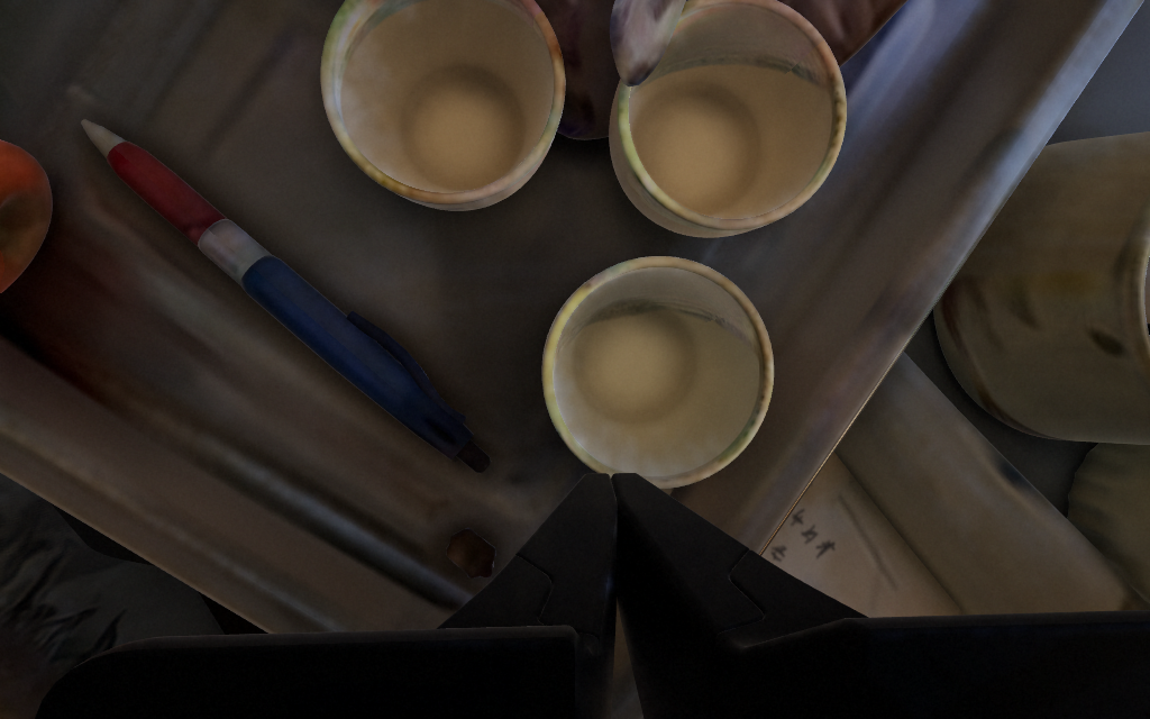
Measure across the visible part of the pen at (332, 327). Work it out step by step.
Actual size: about 14.9 cm
Opposite edges: (83, 127), (485, 451)
Apparent size = sqrt((485 - 83)^2 + (451 - 127)^2) = 516 px
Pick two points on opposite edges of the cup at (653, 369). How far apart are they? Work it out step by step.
Actual size: about 5.8 cm
Opposite edges: (544, 344), (771, 396)
Apparent size = sqrt((771 - 544)^2 + (396 - 344)^2) = 233 px
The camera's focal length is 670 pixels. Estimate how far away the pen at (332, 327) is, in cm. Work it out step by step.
Distance = focal length * actual size / apparent size = 670 * 14.9 / 516 = 19.3 cm
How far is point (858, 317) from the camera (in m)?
0.192
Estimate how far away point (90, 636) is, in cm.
37.6
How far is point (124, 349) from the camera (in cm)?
20.7
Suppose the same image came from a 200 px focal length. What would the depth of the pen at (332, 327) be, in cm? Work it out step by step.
Distance = focal length * actual size / apparent size = 200 * 14.9 / 516 = 5.8 cm
